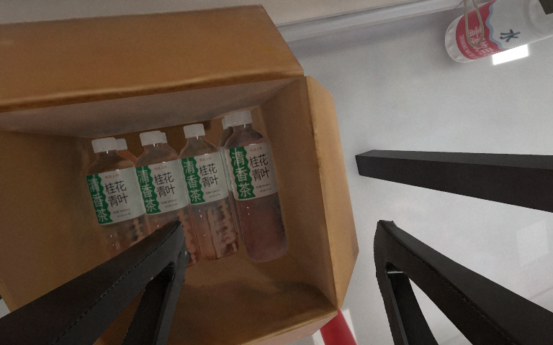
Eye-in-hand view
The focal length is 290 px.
the tea bottle @ <209, 174> camera distance (cm): 40.6
farther from lens, pixel <319, 226> or pixel <402, 172>: pixel <402, 172>
pixel <151, 281> z distance from camera (cm): 8.9
